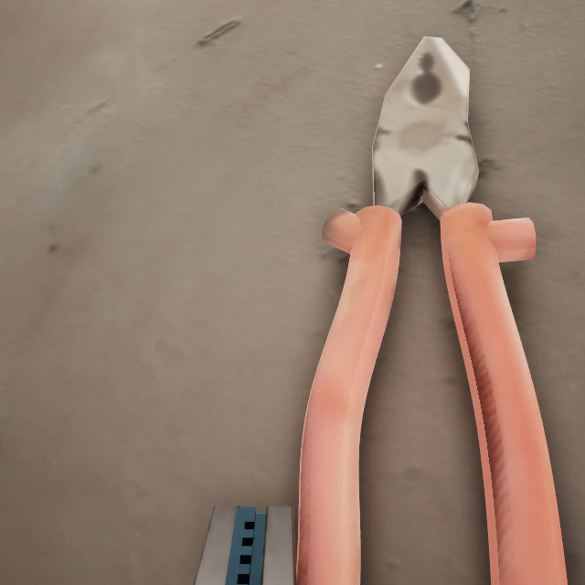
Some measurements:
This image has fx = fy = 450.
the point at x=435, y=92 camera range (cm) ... 15.6
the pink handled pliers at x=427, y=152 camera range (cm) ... 14.5
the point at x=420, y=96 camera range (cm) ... 15.7
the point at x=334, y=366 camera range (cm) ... 11.6
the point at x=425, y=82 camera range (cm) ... 15.9
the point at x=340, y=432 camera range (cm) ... 10.9
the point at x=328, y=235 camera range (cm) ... 13.9
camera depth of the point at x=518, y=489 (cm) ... 9.5
